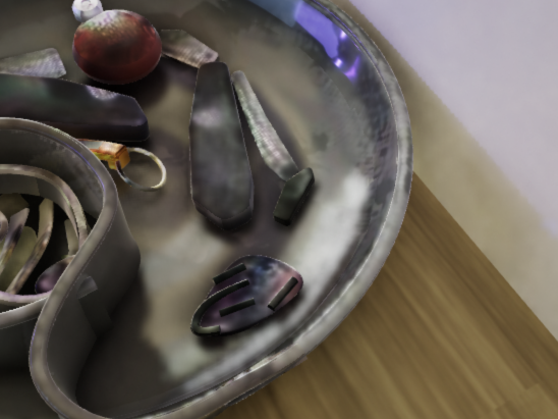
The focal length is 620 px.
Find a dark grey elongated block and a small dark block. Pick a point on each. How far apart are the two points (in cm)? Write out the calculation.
Dark grey elongated block: at (227, 149), depth: about 29.9 cm
Small dark block: at (295, 191), depth: about 29.2 cm
Difference across the image: about 3.9 cm
Depth difference = 29.9 - 29.2 = 0.7 cm
Straight-line distance = sqrt(difference across the image^2 + depth difference^2) = sqrt(3.9^2 + 0.7^2) = 4.0 cm
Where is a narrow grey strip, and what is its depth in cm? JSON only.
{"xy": [286, 170], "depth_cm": 30.5}
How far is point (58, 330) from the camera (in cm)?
21.6
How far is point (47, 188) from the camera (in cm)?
27.4
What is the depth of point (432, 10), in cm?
26.8
